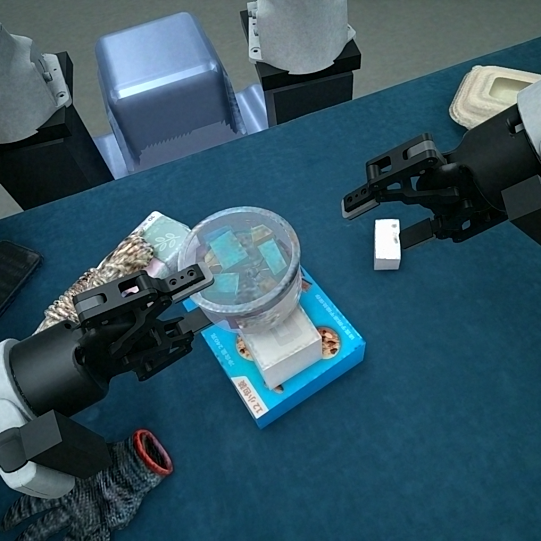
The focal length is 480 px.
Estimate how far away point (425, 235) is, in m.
0.48
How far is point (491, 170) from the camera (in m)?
0.36
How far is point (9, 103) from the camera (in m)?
0.74
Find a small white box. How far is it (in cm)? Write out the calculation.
Location: (389, 235)
Endpoints: (387, 219), (387, 269)
Size in the image = 269 - 219 = 50 px
Physical size ≈ 6.4 cm
Depth = focal length · physical size / size in the image = 480 · 6.4 / 50 = 61.4 cm
